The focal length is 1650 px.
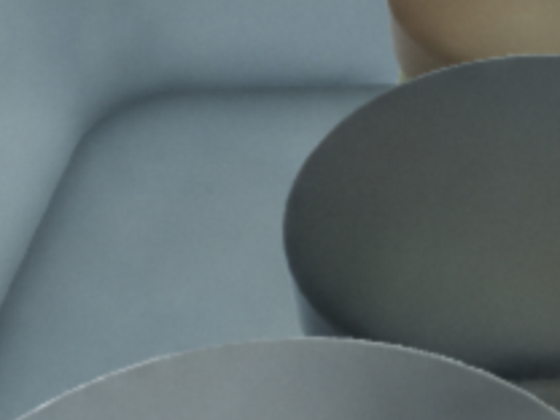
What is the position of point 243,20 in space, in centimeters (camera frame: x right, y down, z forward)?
(-0.9, -5.0, 44.1)

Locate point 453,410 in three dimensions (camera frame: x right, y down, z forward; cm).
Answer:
(1.8, 2.1, 16.9)

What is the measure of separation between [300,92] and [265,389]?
10.97 inches

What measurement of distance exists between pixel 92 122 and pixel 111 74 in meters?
0.01

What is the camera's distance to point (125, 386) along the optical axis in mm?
179

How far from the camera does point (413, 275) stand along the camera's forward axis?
200 millimetres

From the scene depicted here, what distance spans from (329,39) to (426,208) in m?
0.23

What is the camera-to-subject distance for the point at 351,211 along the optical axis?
21.0cm

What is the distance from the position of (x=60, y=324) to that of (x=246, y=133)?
0.08m

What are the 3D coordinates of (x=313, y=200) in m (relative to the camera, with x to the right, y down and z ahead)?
(0.004, -0.001, 0.213)

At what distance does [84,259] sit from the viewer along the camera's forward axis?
1.349ft

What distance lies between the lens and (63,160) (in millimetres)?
439

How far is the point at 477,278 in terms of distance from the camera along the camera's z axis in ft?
0.65

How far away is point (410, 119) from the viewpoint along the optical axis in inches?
8.79

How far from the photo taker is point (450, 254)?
202 millimetres

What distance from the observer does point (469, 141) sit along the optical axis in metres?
0.22
